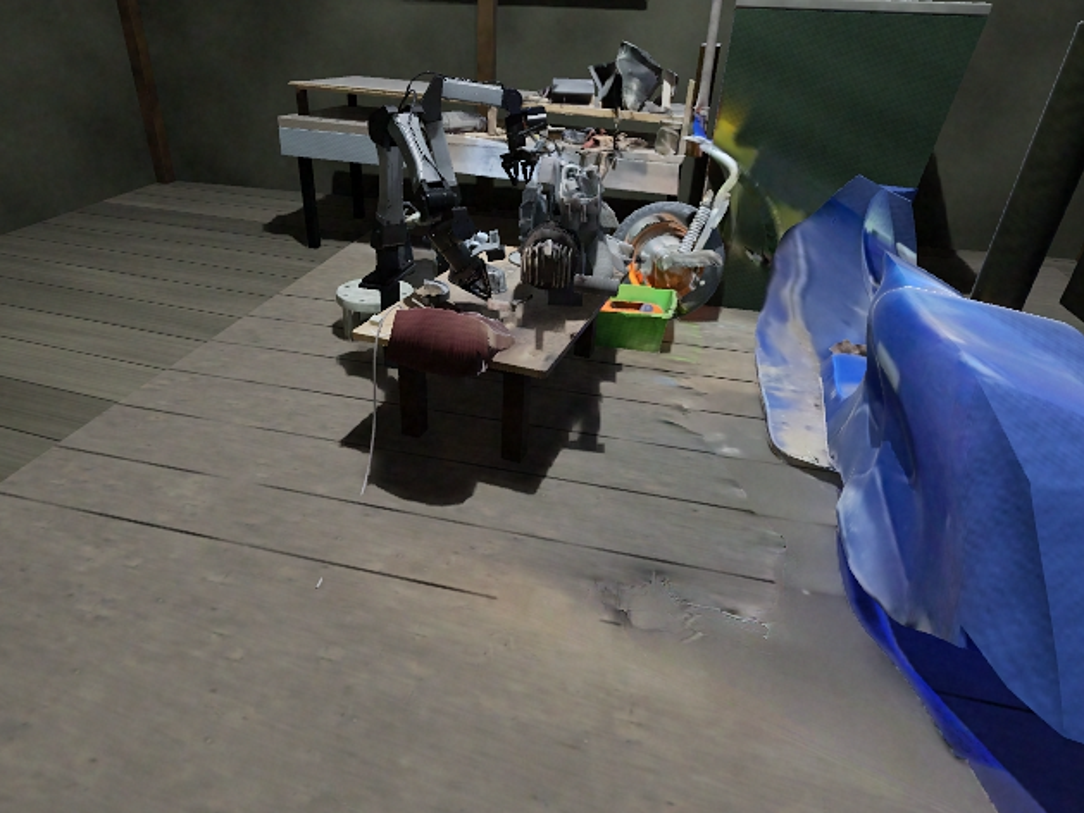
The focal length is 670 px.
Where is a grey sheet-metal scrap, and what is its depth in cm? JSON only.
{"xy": [629, 80], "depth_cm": 222.8}
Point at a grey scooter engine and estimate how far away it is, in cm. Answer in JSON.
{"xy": [557, 250], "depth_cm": 144.2}
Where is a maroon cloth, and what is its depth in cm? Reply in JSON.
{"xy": [426, 335], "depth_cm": 135.4}
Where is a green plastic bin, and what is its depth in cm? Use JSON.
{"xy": [607, 326], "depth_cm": 205.1}
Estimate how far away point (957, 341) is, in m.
1.099
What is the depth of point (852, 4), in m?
1.855
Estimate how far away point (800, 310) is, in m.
2.021
